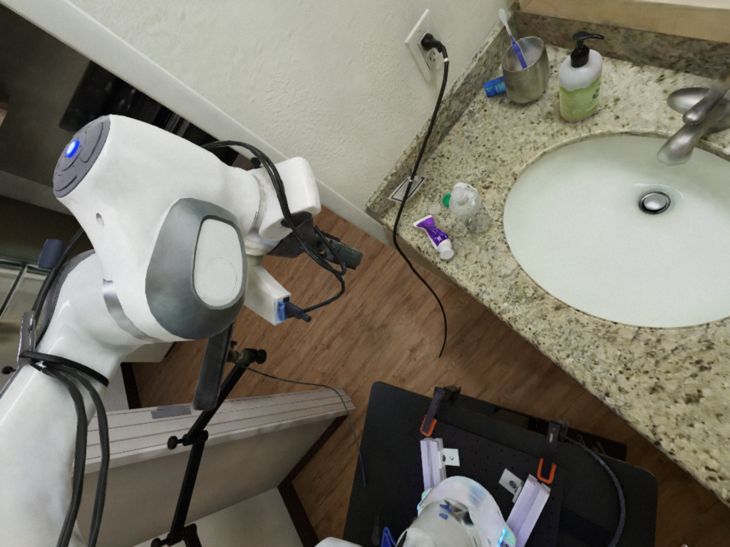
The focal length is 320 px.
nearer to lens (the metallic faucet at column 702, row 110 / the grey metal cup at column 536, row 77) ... The metallic faucet.
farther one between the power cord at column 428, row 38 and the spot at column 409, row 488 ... The spot at column 409, row 488.
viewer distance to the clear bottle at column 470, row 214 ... 24.0 inches.
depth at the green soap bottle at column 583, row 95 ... 22.9 inches.
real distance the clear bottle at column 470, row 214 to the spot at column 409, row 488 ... 26.1 inches.
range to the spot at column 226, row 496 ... 55.9 inches.
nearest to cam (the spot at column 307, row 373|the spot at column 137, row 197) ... The spot at column 137, row 197.
